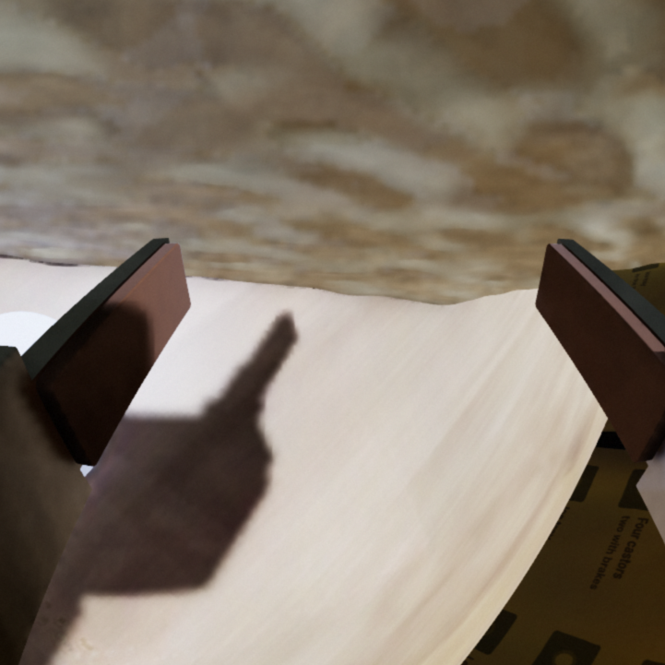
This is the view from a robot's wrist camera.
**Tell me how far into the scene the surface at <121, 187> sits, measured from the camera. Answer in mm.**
86 mm

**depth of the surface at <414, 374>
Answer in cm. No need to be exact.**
24 cm

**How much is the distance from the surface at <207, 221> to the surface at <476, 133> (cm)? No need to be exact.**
8 cm

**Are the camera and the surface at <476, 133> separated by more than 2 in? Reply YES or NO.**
YES

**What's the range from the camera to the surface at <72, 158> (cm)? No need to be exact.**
7 cm

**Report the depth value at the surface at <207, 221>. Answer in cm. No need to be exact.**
11 cm

